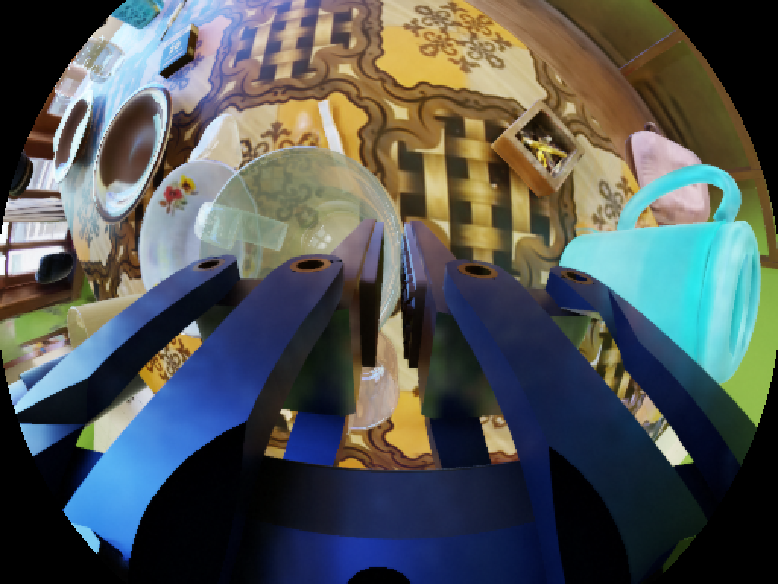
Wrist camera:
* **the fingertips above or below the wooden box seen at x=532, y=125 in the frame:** Below.
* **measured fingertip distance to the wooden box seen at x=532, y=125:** 26.4cm.
